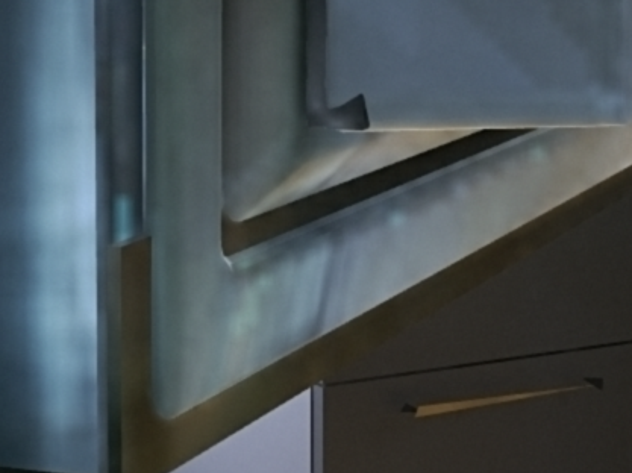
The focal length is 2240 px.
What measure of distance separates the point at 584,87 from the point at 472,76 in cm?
1.4

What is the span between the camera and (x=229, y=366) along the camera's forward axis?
0.936 ft

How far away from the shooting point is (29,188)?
0.841 ft

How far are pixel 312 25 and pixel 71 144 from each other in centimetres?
4.3

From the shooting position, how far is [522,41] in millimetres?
276

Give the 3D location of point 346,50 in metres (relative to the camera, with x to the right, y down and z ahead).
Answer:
(0.004, -0.023, 0.281)

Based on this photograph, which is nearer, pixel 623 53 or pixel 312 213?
pixel 623 53

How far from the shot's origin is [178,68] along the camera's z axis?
26.3 centimetres

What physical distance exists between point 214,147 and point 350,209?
0.058 m

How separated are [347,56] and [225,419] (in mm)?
49

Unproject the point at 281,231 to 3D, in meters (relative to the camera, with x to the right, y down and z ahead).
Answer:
(-0.005, -0.001, 0.302)

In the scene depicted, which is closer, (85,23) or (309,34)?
(85,23)

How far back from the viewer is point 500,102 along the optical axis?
0.278m

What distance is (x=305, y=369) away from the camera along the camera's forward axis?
1.034 ft

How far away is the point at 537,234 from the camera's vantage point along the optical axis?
0.433 metres

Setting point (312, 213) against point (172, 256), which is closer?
point (172, 256)

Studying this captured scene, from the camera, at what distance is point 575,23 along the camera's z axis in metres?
0.274

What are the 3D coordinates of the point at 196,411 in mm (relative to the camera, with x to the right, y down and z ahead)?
(-15, 22, 279)

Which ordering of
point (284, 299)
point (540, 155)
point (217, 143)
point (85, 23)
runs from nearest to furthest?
point (85, 23) < point (217, 143) < point (284, 299) < point (540, 155)

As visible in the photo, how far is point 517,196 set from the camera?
0.411m

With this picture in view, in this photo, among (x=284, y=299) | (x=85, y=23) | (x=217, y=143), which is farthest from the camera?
(x=284, y=299)

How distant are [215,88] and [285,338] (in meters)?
0.047

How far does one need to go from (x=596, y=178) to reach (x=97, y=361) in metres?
0.234
